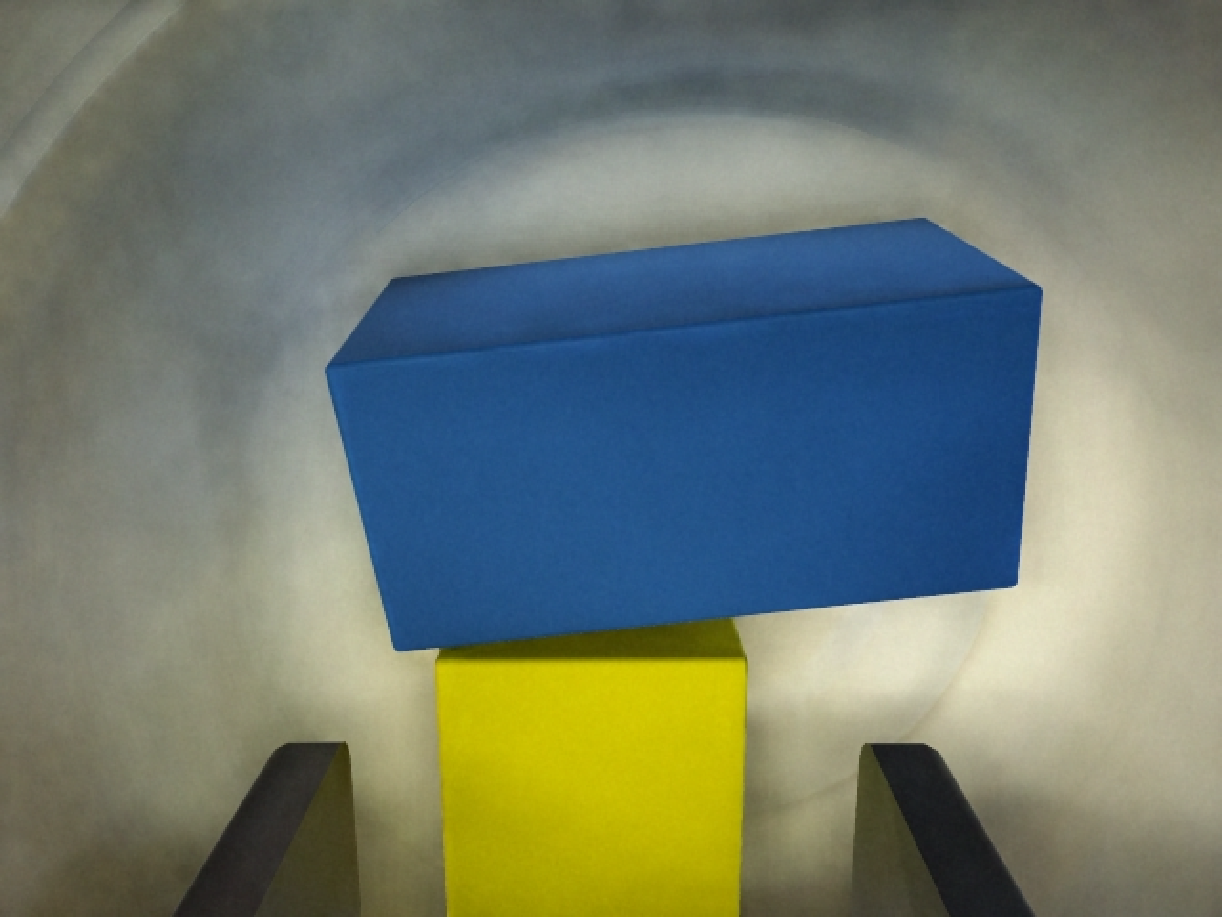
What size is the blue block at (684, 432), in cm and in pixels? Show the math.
Physical size: about 5.9 cm
Edges: (347, 468), (1032, 395)
Size in pixels = sqrt((1032 - 347)^2 + (468 - 395)^2) = 689 px
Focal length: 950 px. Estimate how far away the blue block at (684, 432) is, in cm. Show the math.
Distance = focal length * physical size / size in pixels = 950 * 5.9 / 689 = 8.1 cm
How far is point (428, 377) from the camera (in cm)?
7.9
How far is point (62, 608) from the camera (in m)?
0.09
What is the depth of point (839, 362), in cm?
8.0
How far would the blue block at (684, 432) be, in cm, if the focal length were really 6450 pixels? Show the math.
Distance = focal length * physical size / size in pixels = 6450 * 5.9 / 689 = 55.2 cm
